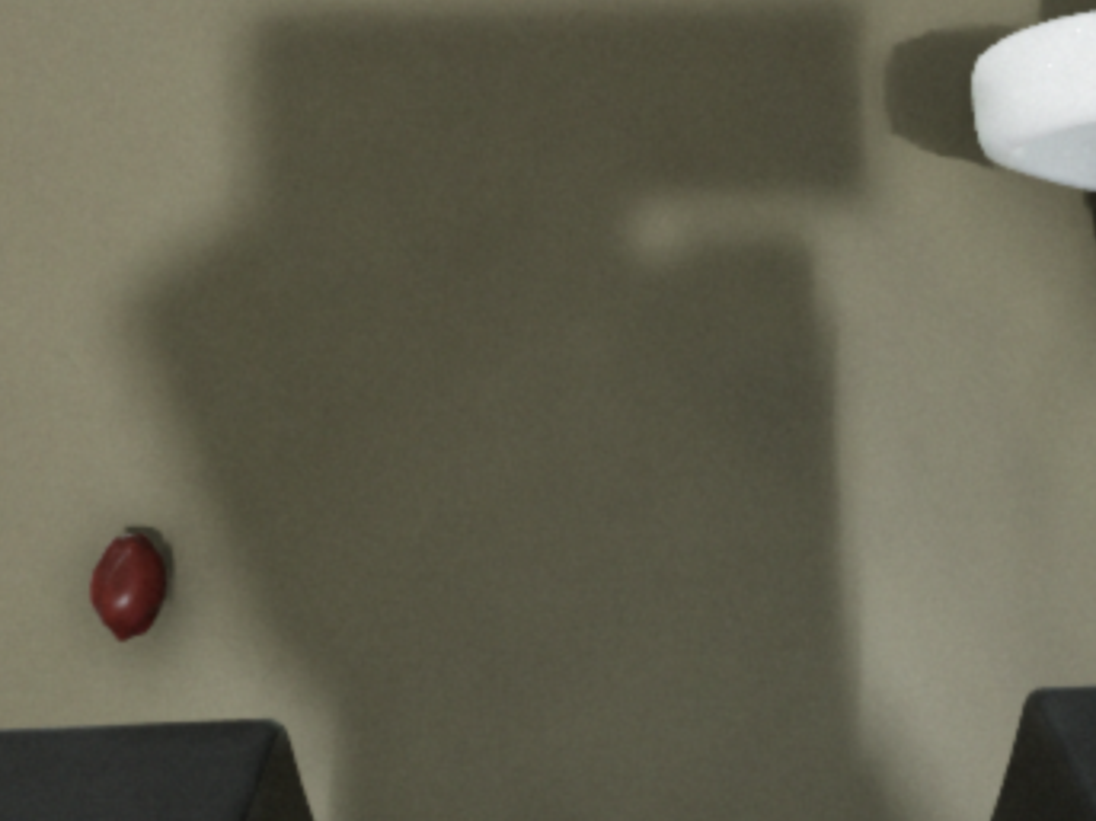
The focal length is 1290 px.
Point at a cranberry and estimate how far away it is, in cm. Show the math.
Pixel: (129, 579)
Opposite edges: (129, 534), (129, 638)
Size in the image = 638 - 534 = 104 px
True size ≈ 1.5 cm
Depth = focal length × true size / size in the image = 1290 × 1.5 / 104 = 18.6 cm
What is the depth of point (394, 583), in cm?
20.3
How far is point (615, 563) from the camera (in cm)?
20.4
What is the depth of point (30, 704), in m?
0.198
